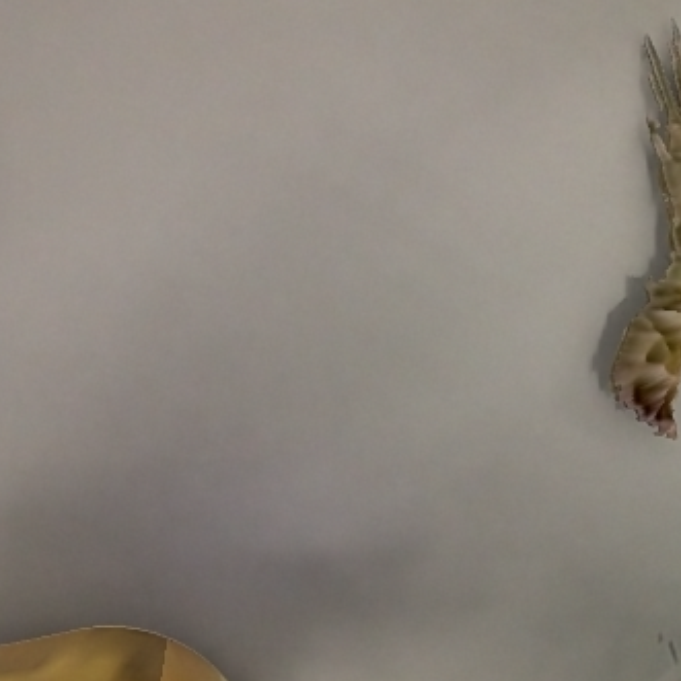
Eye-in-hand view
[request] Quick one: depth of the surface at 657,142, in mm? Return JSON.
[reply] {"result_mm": 185}
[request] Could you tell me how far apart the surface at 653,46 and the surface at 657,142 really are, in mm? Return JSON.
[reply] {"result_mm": 42}
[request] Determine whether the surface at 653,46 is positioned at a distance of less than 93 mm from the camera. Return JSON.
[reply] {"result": false}
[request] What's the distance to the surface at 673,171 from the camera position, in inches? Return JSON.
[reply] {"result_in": 7.2}
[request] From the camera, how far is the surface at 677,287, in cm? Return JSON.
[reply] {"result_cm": 17.7}
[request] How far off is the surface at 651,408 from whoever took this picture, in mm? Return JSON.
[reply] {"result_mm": 180}
